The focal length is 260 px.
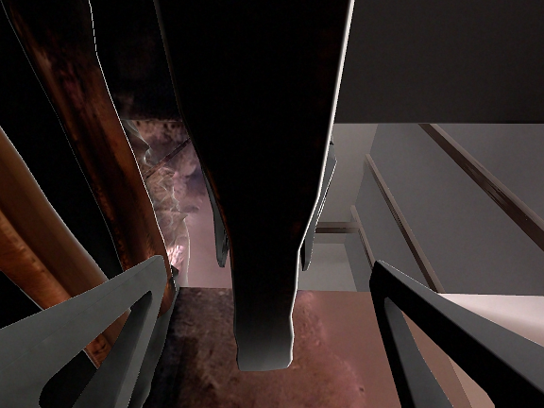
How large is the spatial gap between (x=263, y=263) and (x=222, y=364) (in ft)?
1.296

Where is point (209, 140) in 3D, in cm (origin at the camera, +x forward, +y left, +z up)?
(10.9, 2.6, 2.7)

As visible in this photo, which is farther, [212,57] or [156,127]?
[156,127]

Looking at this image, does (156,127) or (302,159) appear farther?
(156,127)

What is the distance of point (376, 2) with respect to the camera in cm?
116.0

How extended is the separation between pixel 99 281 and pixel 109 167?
12.2cm

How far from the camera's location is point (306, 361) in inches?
18.50

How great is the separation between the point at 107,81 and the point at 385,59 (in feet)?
4.567

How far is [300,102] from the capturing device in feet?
0.318

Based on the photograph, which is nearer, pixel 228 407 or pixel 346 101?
pixel 228 407

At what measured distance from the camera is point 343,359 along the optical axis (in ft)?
1.560

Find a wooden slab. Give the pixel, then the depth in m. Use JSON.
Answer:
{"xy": [57, 49], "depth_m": 0.212}

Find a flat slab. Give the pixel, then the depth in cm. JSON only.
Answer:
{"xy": [237, 75], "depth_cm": 9.1}

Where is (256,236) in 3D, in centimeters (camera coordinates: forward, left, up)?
(14.5, 0.9, -1.8)

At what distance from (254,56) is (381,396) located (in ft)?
1.753

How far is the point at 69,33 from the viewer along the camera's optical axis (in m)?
0.221

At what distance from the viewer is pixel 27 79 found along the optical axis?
0.685ft

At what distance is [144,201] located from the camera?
0.342m

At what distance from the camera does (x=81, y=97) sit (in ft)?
0.786
